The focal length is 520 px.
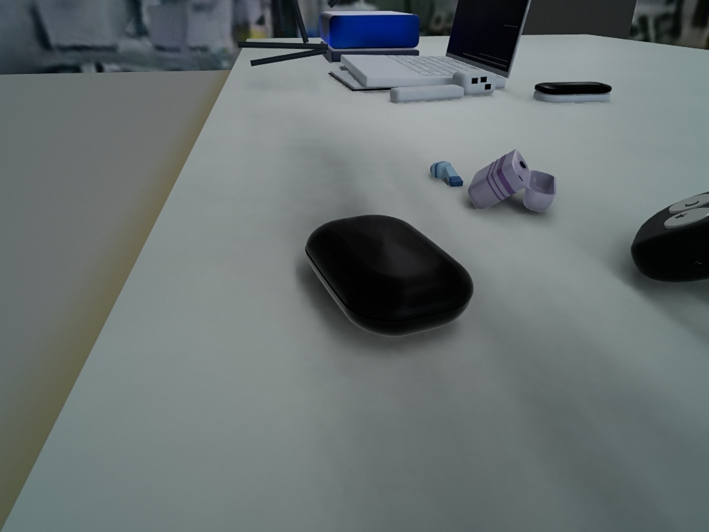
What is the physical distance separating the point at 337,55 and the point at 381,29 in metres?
0.107

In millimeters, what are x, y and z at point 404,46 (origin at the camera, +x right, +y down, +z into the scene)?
(108, -473, 1117)

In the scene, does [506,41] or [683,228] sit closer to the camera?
[683,228]

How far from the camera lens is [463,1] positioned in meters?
0.984

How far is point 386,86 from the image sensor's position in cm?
76.4

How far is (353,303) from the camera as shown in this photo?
0.683ft

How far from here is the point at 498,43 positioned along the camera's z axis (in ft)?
2.697

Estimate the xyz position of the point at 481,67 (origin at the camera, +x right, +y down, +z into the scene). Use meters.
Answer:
(0.215, -0.335, 0.878)

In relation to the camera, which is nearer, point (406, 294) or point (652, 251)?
point (406, 294)

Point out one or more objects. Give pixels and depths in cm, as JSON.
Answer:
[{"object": "lavender earbud case", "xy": [540, 189], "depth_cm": 36.9}, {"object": "light blue earbud", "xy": [442, 167], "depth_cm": 40.2}, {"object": "black earbud case", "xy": [377, 249], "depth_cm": 23.1}, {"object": "light grey hub", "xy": [463, 86], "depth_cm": 72.5}]

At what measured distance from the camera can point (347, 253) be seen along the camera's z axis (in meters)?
0.231

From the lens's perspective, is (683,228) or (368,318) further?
(683,228)

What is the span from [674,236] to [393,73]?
0.624 m

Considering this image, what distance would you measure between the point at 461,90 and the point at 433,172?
351mm

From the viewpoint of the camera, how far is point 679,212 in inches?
10.30

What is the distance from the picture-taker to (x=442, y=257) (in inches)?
8.96

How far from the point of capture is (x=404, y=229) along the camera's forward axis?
0.253 m

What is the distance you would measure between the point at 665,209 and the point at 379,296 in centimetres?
18.0
